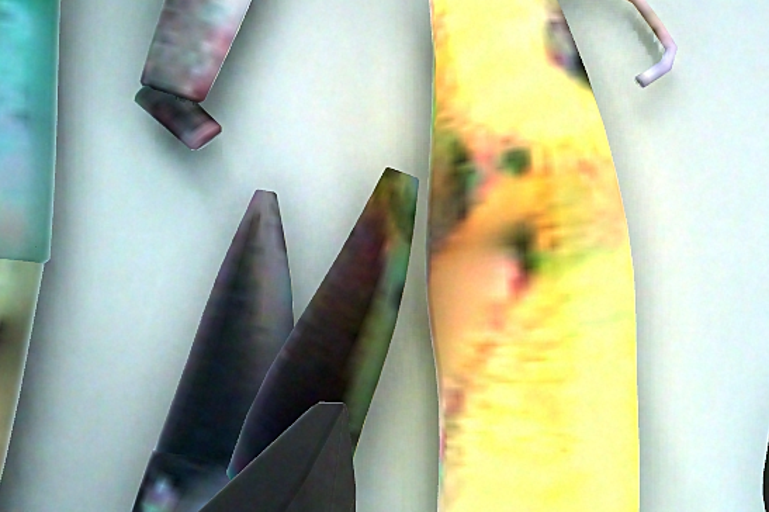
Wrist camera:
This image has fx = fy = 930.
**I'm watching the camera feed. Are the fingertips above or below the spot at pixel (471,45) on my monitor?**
Below

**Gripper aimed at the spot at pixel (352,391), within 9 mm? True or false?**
False

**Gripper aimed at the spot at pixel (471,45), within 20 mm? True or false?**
False

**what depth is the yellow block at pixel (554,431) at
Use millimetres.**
105 mm

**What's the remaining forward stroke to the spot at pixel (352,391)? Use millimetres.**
11 mm

